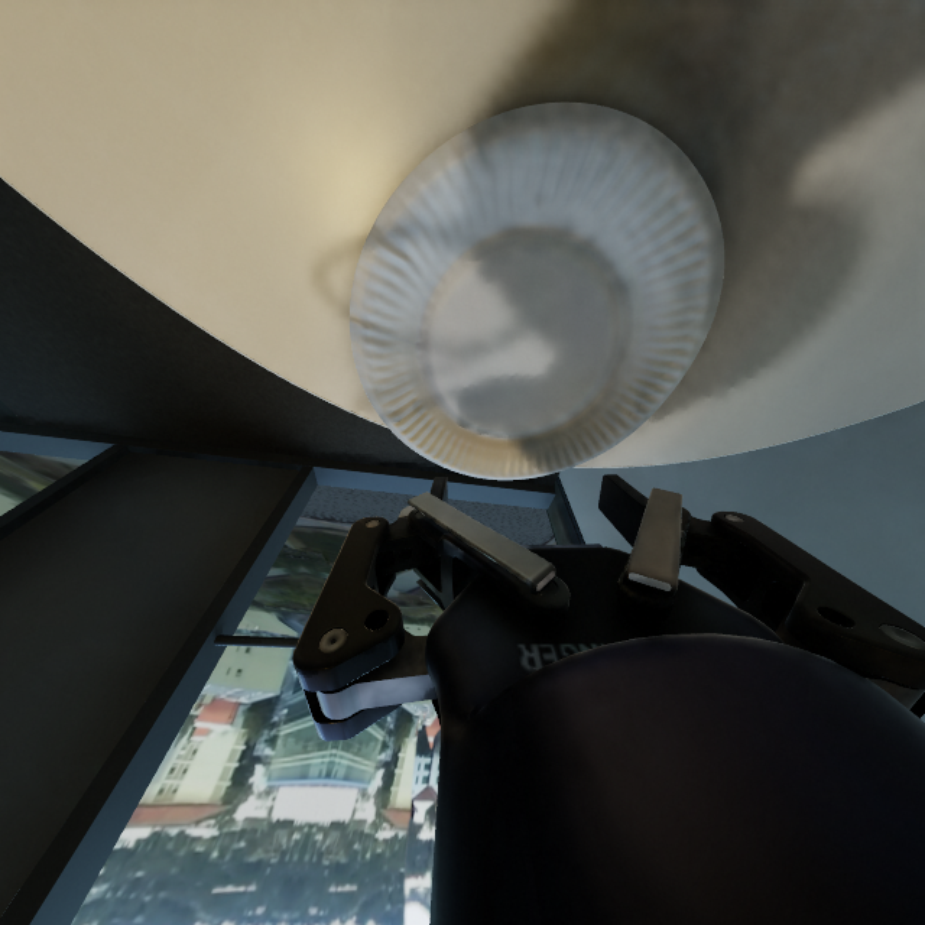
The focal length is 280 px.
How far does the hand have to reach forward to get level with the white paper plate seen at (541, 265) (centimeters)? 5 centimeters along the approach axis.
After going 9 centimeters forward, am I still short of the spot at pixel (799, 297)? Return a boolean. false
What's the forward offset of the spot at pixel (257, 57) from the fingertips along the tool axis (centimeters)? 2 centimeters forward.
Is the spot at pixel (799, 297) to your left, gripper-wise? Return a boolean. false
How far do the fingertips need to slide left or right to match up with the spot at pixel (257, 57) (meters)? Looks like 0.12 meters to the left.
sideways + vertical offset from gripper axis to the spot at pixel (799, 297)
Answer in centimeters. Move the gripper 19 centimeters to the right and 11 centimeters up.
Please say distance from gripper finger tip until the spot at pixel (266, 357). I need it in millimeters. Roughly 205 millimeters.
